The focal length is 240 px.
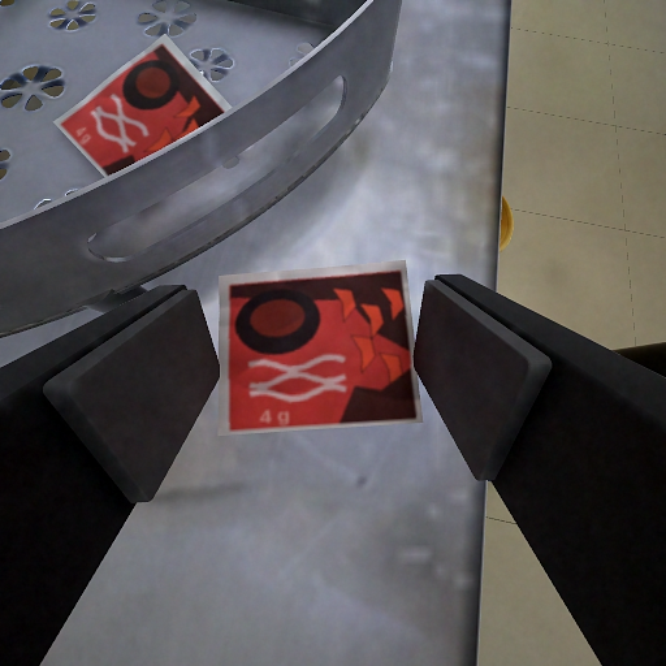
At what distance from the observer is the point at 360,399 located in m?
0.07

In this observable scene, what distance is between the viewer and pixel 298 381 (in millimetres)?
71

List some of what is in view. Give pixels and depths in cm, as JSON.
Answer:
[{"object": "red packet", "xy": [289, 376], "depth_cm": 7.1}]

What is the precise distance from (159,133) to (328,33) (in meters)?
0.09

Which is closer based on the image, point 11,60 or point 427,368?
point 427,368

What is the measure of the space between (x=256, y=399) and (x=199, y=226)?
0.06 meters

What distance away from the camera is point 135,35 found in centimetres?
11.5

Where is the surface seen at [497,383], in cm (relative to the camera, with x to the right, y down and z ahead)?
(2.5, 0.8, 3.8)

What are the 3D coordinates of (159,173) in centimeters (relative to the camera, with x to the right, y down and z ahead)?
(-4.4, -4.0, 6.2)

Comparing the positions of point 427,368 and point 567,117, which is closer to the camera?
point 427,368

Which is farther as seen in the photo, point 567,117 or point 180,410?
point 567,117

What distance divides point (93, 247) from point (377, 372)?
10.9 centimetres

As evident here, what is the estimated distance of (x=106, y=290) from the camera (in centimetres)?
8.2

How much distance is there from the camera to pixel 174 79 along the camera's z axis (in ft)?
0.33

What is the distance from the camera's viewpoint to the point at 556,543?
3.2 centimetres

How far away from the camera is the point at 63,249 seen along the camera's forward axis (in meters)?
0.06

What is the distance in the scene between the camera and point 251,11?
119 mm

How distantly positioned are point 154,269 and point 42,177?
0.07m
